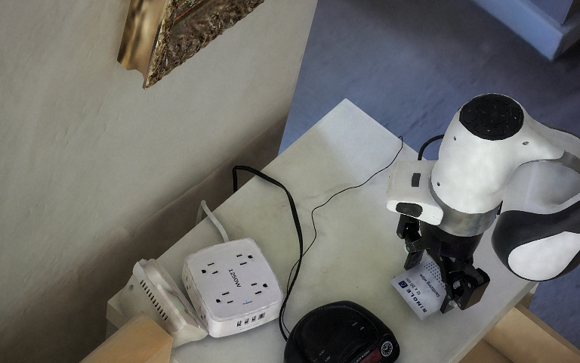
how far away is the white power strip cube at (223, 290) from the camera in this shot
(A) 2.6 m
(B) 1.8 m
A
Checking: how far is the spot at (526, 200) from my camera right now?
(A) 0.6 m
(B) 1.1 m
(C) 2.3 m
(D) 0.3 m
C
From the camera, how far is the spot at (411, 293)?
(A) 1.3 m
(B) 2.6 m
B
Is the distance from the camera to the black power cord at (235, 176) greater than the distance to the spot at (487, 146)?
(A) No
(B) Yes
B
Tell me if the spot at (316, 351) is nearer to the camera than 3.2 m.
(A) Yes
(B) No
A
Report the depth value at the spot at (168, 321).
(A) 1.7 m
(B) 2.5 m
B
